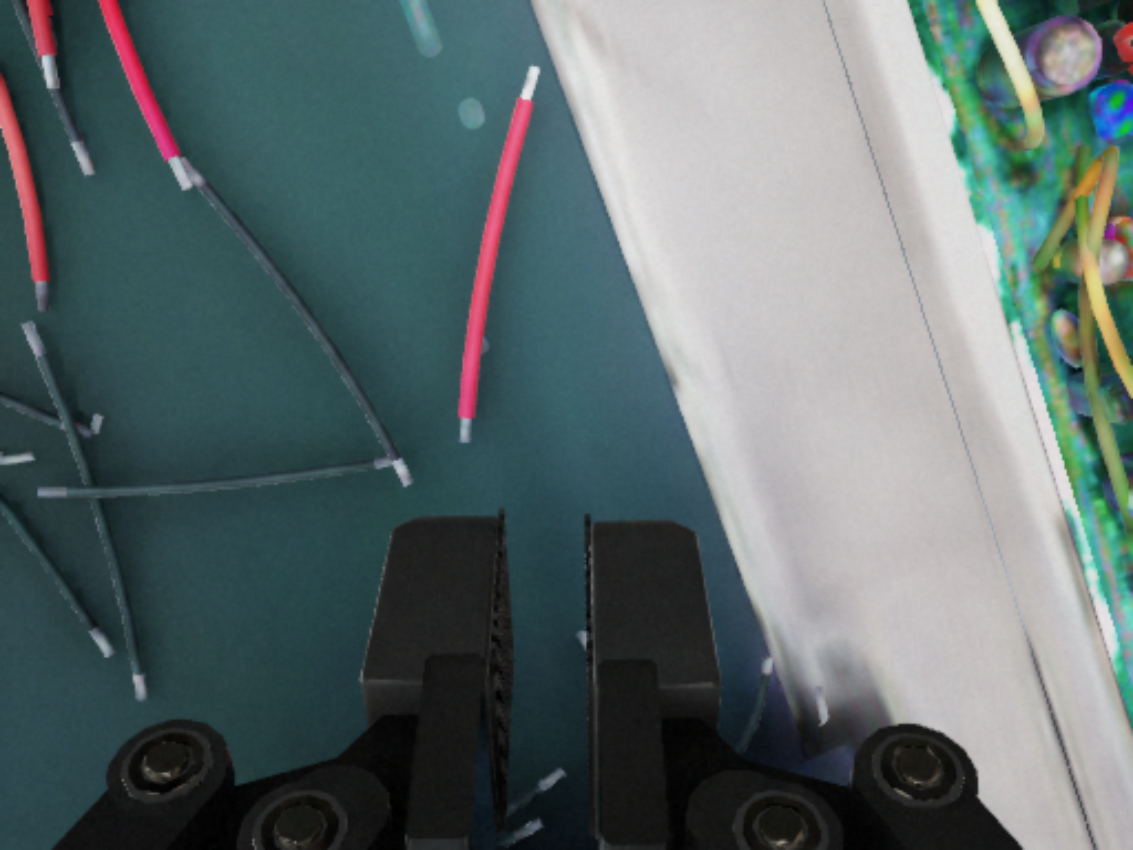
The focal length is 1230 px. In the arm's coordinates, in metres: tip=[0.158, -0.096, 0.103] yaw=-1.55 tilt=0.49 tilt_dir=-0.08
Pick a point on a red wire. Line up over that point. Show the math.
Red wire: at (472, 366)
Going straight down, the gripper lands at: (531, 427)
Gap right in the image ≈ -0.008 m
Gap up in the image ≈ 0.009 m
Image right, in the arm's axes = (cos(yaw), sin(yaw)) = (cos(-1.55), sin(-1.55)) = (0.021, -1.000)
Image up, in the arm's axes = (-sin(yaw), cos(yaw)) = (1.000, 0.021)
Move = gap right × image right + gap up × image up = -0.008 × (0.021, -1.000) + 0.009 × (1.000, 0.021) = (0.009, 0.008) m
New position = tip + move = (0.158, -0.096) + (0.009, 0.008) = (0.167, -0.088) m
Distance to move = √(0.009² + 0.008²) = 0.012 m
Lined up before the move (within 0.02 m)? 0.012 < 0.02, so yes
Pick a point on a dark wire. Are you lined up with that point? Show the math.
Dark wire: at (98, 508)
Going straight down, the gripper lands at: (531, 427)
Gap right in the image ≈ -0.058 m
Gap up in the image ≈ -0.010 m
Image right, in the arm's axes = (cos(yaw), sin(yaw)) = (cos(-1.55), sin(-1.55)) = (0.021, -1.000)
Image up, in the arm's axes = (-sin(yaw), cos(yaw)) = (1.000, 0.021)
Move = gap right × image right + gap up × image up = -0.058 × (0.021, -1.000) + (-0.010) × (1.000, 0.021) = (-0.011, 0.058) m
New position = tip + move = (0.158, -0.096) + (-0.011, 0.058) = (0.147, -0.038) m
Distance to move = √((-0.011)² + 0.058²) = 0.059 m
Lined up (within 0.02 m)? 0.059 ≥ 0.02, so no
